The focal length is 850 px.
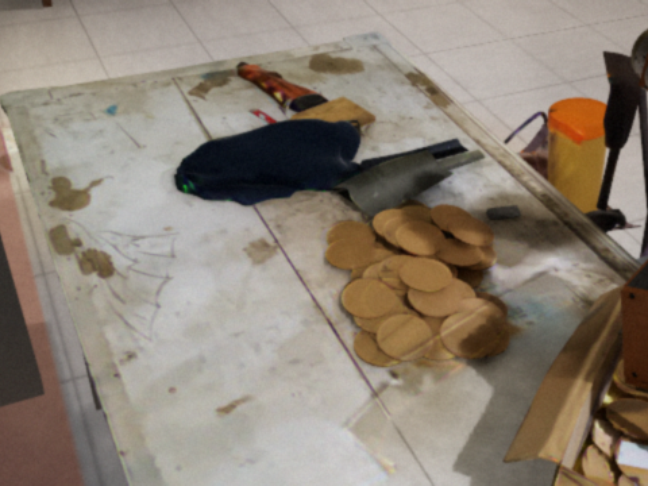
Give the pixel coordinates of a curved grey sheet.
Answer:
(389,185)

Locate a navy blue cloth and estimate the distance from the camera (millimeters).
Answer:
[313, 159], 1063 millimeters

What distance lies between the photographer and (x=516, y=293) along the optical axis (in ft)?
2.992

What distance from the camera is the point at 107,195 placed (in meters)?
1.044

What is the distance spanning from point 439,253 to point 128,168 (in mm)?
417

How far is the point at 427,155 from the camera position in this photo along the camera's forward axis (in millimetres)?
1083

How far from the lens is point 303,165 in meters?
1.054

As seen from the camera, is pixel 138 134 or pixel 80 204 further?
pixel 138 134

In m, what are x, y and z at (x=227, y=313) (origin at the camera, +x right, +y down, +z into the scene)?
(-0.100, 0.073, 0.883)

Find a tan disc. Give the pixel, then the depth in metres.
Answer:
(353, 249), 0.957 metres

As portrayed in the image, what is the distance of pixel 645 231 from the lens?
1.619 metres

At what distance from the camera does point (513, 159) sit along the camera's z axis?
44.09 inches

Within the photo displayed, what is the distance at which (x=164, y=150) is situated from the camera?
1124mm

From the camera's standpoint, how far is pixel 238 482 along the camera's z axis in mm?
721

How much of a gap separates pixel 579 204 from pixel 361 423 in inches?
39.49

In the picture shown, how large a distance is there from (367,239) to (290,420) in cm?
27.1

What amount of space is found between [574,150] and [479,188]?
0.571 meters

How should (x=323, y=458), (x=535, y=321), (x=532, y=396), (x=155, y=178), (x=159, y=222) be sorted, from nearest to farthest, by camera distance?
1. (x=323, y=458)
2. (x=532, y=396)
3. (x=535, y=321)
4. (x=159, y=222)
5. (x=155, y=178)

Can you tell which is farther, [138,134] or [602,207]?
[602,207]

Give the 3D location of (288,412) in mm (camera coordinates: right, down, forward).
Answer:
(-33, 155, 781)
